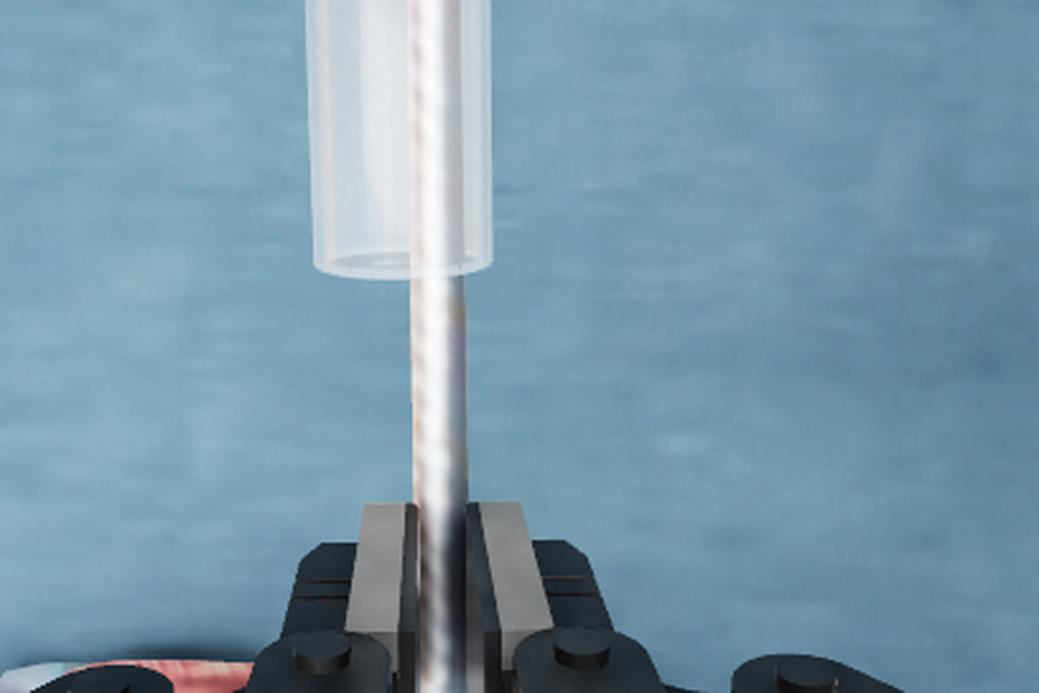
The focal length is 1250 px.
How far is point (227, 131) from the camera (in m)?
0.266
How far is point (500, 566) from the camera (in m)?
0.131
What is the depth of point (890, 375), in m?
0.278
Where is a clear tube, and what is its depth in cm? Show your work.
Pixel: (370, 164)
Opposite edges: (308, 80), (491, 75)
Apparent size = √((491 - 308)² + (80 - 75)²) = 183 px
True size ≈ 2.0 cm
Depth = focal length × true size / apparent size = 1250 × 2.0 / 183 = 13.7 cm
